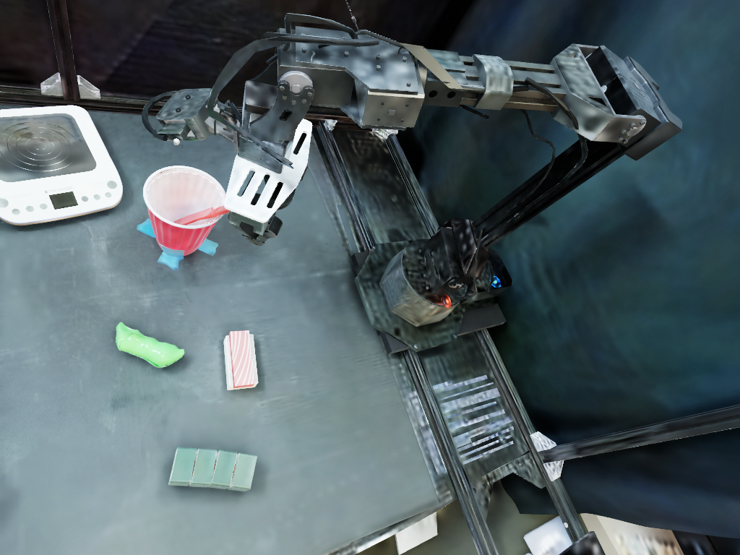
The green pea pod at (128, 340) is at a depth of 518 mm.
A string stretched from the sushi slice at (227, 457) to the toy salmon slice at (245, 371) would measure 107 mm.
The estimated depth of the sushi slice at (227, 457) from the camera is 500 mm.
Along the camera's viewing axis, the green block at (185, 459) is 481 mm out.
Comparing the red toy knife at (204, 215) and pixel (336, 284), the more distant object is pixel (336, 284).
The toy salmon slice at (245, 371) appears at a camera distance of 561 mm.
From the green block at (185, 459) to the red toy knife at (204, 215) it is 306 mm.
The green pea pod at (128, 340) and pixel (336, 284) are 323 mm apart.
